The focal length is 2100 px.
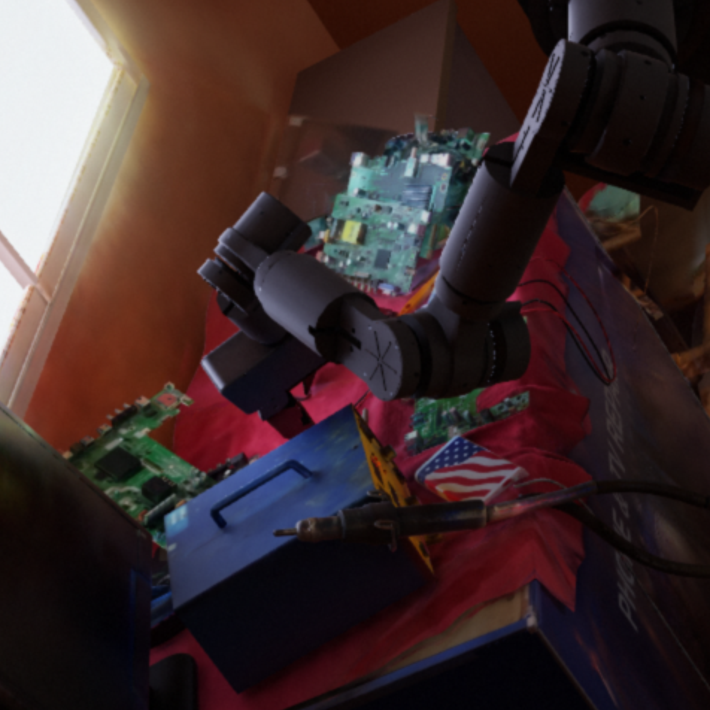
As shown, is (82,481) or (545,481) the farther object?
(82,481)

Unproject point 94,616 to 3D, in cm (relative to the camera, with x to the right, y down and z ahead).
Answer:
(-27.7, 27.8, 222.8)

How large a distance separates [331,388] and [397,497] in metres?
0.427

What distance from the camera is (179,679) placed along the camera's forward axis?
7.607 ft

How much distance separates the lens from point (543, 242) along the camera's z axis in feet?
8.948

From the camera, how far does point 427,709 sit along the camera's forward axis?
7.042 feet

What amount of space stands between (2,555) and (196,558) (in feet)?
0.699

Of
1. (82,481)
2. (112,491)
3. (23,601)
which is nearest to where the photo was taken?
(23,601)

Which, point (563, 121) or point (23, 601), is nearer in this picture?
point (563, 121)

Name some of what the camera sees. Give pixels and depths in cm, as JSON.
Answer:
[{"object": "hot air gun", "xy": [306, 530], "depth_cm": 210.2}, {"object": "looping cable", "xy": [564, 495], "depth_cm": 217.4}, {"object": "flag patterned box", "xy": [457, 470], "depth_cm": 231.9}]

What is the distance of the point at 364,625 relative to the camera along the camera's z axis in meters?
2.223

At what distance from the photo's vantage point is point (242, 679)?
7.323 ft

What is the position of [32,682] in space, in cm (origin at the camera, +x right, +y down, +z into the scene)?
(-31.4, 31.8, 203.8)

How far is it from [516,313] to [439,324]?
0.081 meters

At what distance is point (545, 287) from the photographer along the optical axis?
8.718ft

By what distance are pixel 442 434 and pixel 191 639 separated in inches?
14.65

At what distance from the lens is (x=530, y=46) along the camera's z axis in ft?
13.903

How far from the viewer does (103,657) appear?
7.179 ft
